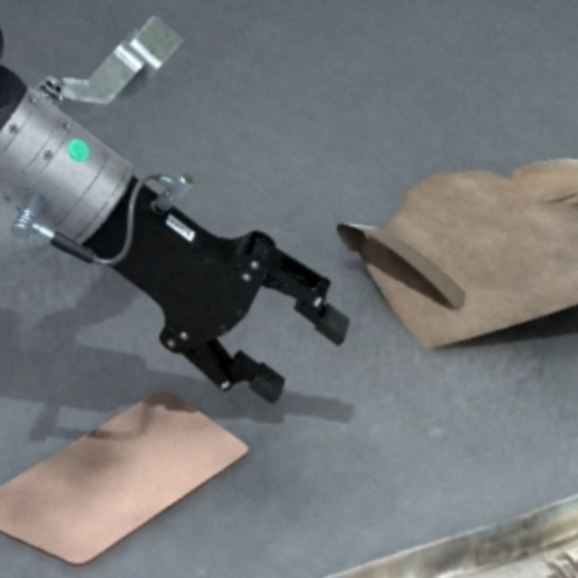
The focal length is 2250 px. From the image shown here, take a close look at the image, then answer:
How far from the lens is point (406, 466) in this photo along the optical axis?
128.7cm

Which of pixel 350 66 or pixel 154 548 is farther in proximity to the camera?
pixel 350 66

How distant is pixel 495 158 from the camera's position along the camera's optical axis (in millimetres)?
1576

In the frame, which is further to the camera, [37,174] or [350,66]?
[350,66]

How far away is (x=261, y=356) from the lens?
1385 millimetres

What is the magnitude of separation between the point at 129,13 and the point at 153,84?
0.395 feet

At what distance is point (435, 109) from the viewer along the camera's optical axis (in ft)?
5.374

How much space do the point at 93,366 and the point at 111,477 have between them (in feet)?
0.378

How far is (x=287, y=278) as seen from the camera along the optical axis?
1.257 metres

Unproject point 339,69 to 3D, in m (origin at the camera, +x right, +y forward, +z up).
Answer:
(0.038, 1.695, 0.164)

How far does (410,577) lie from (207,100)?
57.3 cm

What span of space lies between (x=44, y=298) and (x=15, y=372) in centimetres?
8.2

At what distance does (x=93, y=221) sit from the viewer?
1.238 meters

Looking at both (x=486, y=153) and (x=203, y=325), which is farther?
(x=486, y=153)

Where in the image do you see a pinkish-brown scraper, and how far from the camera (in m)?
(82, 520), 1.254 m

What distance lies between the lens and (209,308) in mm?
1277

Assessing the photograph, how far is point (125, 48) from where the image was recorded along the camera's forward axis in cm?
133.1

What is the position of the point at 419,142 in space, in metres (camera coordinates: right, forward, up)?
(0.093, 1.599, 0.104)
